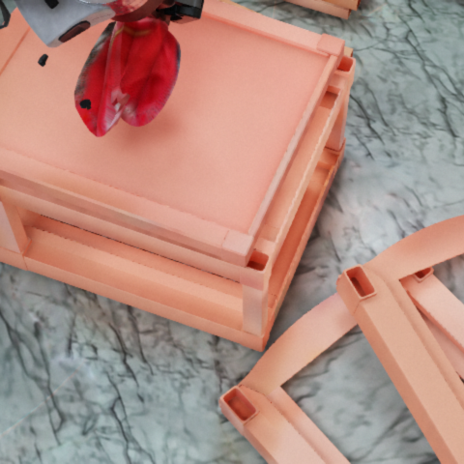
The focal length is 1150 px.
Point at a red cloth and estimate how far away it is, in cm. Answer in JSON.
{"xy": [136, 86], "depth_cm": 112.1}
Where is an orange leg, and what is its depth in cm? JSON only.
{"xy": [251, 315], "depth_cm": 125.5}
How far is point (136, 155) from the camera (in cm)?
118.7
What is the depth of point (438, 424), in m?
1.211
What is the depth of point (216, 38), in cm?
126.7
